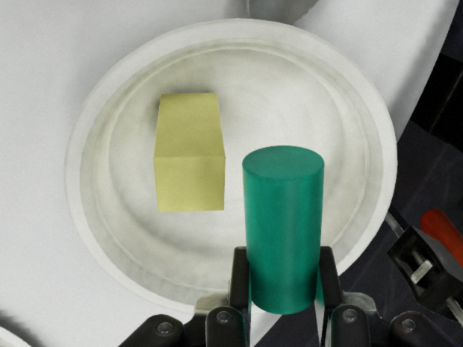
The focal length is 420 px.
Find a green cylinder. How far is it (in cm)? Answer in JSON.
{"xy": [278, 285], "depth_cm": 15.0}
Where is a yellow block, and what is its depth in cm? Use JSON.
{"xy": [182, 142], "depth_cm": 17.5}
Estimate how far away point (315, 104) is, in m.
0.223
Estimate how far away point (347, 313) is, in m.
0.126
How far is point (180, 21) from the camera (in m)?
0.207
